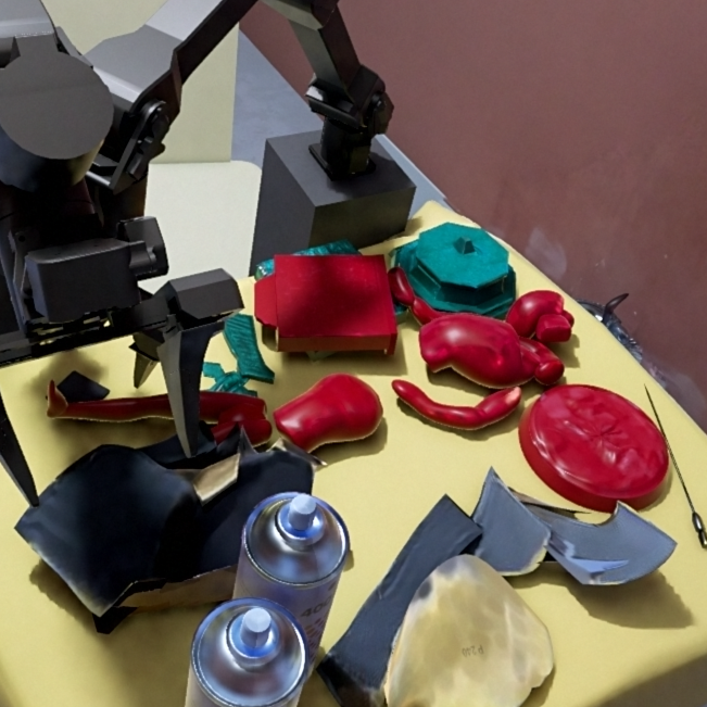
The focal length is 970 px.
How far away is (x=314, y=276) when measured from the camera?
968mm

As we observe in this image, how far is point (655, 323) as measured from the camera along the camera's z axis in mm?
1743

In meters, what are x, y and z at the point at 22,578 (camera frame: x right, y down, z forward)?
(-0.251, 0.170, 0.744)

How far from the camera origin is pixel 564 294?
42.62 inches

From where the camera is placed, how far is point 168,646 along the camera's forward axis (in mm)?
728

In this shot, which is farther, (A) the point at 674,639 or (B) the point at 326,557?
(A) the point at 674,639

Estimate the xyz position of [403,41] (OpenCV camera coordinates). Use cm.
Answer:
(11.2, -69.8, 213.3)

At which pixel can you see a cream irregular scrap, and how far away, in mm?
[446,664], 746 mm

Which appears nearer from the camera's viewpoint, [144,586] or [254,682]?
[254,682]

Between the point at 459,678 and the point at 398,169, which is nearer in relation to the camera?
the point at 459,678

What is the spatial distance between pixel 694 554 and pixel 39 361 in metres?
0.610

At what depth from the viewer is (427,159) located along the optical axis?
7.153 feet

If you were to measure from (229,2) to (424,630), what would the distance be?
49.9 cm

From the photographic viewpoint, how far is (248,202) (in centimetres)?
161.0

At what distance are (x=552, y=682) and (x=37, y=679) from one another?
1.248ft

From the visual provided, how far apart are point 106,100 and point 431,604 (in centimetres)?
46.9

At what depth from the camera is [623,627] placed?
806 millimetres

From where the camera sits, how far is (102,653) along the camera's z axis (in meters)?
0.716
